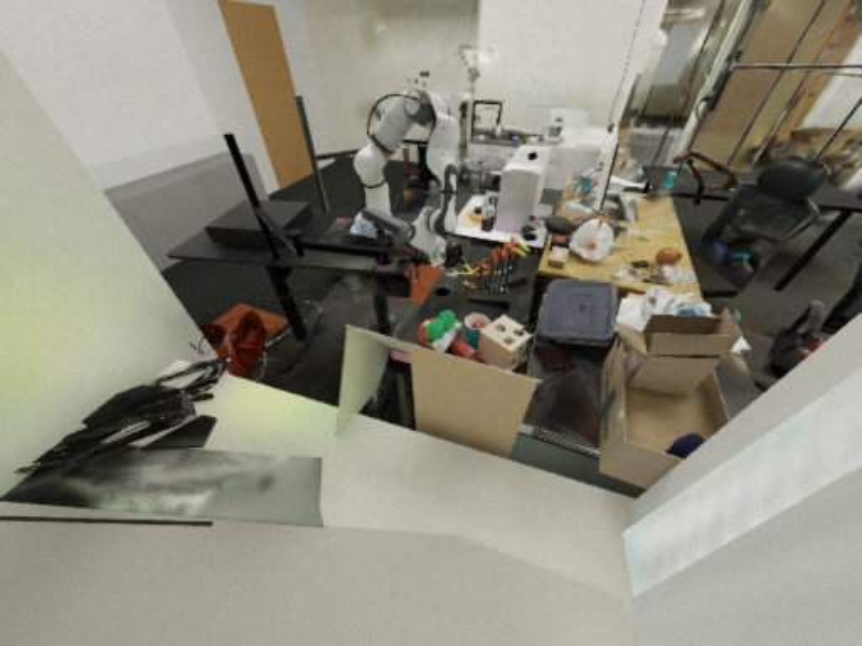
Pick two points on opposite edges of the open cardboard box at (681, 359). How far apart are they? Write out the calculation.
Actual size ~ 22.8 cm
Edge pixels: (677, 314), (685, 396)
Apparent size = sqrt((685 - 677)**2 + (396 - 314)**2) = 82 px
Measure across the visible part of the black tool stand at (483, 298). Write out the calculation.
Actual size ~ 19.8 cm
Edge pixels: (468, 298), (510, 298)
Apparent size = 510 - 468 = 42 px
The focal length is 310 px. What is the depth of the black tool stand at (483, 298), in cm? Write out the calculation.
Distance from the camera = focal length * actual size / apparent size = 310 * 19.8 / 42 = 146.1 cm
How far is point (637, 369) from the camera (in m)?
0.831
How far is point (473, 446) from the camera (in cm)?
102.1
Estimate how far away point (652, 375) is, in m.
0.829
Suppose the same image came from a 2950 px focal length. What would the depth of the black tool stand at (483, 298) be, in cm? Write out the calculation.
Distance from the camera = focal length * actual size / apparent size = 2950 * 19.8 / 42 = 1390.7 cm
